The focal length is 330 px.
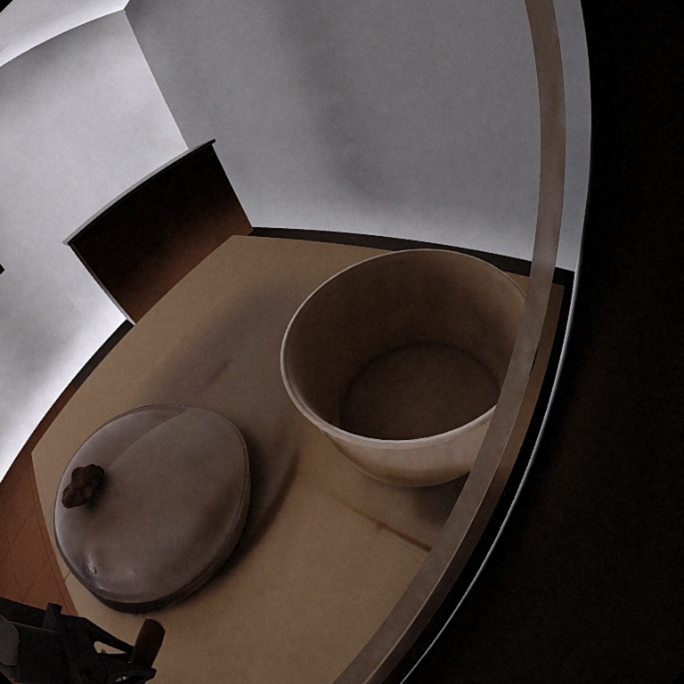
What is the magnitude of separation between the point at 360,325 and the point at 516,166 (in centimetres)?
123.1

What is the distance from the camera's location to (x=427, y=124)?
127.5 centimetres

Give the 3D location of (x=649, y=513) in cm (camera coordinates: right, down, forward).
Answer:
(13.7, 7.6, 8.4)

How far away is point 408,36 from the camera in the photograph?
95.6cm

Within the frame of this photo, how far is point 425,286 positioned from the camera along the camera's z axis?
0.53 m

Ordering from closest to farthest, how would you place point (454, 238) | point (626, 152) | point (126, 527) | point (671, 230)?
point (671, 230), point (626, 152), point (126, 527), point (454, 238)

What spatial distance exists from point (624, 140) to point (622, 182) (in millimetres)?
63

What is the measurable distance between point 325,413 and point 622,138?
2.063 ft

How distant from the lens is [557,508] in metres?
0.27

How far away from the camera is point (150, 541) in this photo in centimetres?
39.6

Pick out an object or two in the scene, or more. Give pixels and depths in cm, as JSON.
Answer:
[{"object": "domed pot lid", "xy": [144, 454], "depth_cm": 49.8}]

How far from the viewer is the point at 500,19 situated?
27.44 inches

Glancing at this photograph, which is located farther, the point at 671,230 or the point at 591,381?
the point at 591,381

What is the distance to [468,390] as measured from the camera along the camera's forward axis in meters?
0.52

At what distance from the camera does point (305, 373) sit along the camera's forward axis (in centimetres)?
46.5

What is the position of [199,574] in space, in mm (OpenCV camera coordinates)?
(-221, 360, 383)

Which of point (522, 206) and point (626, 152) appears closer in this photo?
point (626, 152)

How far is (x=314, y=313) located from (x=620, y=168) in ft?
1.75
